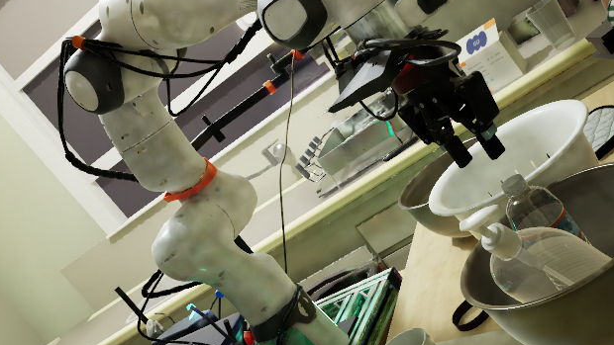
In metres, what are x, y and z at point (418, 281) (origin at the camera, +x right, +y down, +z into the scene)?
(0.199, 0.195, 1.315)

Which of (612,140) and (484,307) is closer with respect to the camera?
(484,307)

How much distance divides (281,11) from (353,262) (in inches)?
59.34

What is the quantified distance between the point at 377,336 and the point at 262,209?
1455 mm

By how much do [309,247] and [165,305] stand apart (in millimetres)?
574

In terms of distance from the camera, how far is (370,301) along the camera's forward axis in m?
1.473

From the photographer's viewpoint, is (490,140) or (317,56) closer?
(490,140)

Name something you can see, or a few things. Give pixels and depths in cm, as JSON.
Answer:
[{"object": "dish rack", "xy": [358, 128], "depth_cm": 254.1}, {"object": "tumbler", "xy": [545, 20], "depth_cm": 192.6}, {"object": "clear pump bottle", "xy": [553, 260], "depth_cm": 71.3}]

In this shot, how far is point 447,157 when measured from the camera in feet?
4.693

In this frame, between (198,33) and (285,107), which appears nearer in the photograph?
(198,33)

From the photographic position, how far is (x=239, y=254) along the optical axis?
127.3 cm

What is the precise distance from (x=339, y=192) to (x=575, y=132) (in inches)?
51.88

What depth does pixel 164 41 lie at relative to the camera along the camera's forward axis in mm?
1023

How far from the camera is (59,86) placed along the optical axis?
1.149m

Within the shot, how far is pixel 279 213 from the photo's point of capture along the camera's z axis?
8.415 ft

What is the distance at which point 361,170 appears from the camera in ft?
7.410

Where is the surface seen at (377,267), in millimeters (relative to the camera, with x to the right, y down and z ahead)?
(155, 208, 1607)

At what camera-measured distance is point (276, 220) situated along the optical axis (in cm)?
249.4
